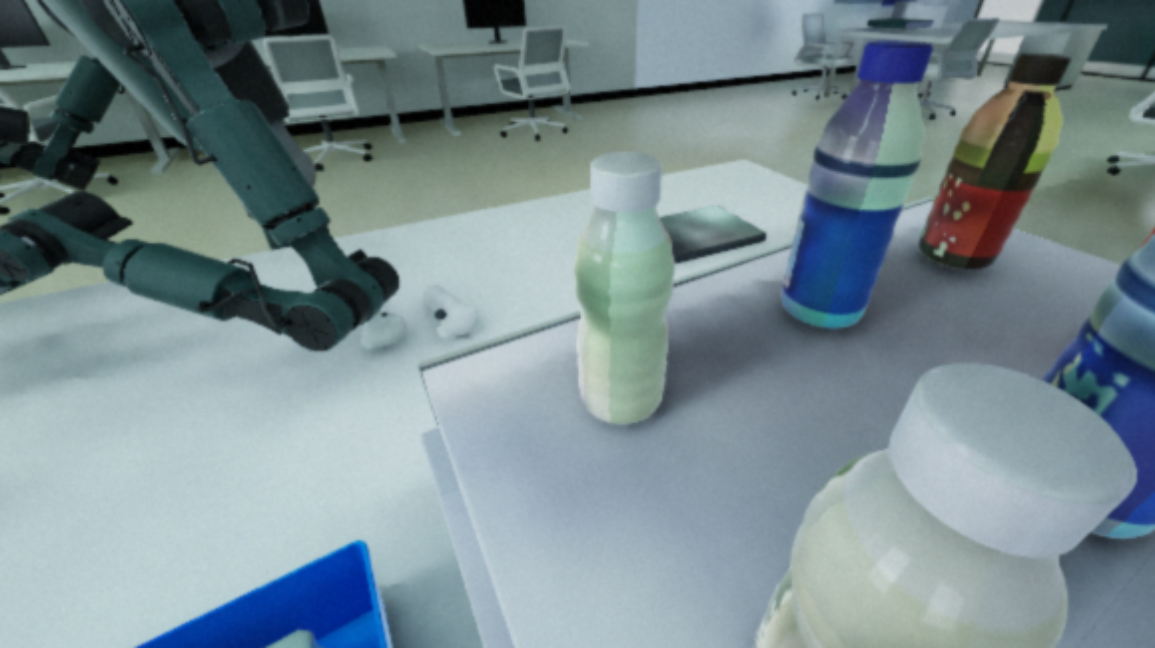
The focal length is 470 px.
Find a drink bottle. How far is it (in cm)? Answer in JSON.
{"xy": [984, 216], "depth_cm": 45.7}
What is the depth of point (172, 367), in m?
0.625
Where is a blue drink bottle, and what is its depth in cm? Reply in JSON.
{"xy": [852, 186], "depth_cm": 34.1}
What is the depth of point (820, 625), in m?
0.135
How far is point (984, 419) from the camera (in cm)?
10.2
